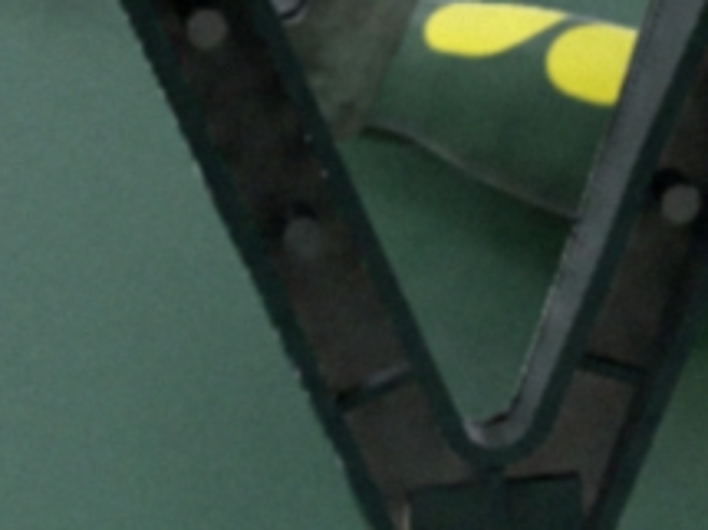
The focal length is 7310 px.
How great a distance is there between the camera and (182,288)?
73.0 cm

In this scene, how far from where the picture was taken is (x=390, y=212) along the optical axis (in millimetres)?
736

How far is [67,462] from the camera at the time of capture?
0.702 metres

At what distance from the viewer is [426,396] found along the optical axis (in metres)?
0.503

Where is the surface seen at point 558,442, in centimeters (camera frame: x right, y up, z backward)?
(1.4, -1.2, -51.0)

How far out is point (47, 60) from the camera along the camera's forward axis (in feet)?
2.558

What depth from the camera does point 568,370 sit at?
50.4 centimetres

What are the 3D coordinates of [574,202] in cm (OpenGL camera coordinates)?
(2.2, 0.6, -71.5)

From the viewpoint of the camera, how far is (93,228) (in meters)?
0.744

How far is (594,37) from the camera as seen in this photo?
0.718m

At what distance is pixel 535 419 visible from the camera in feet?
1.657
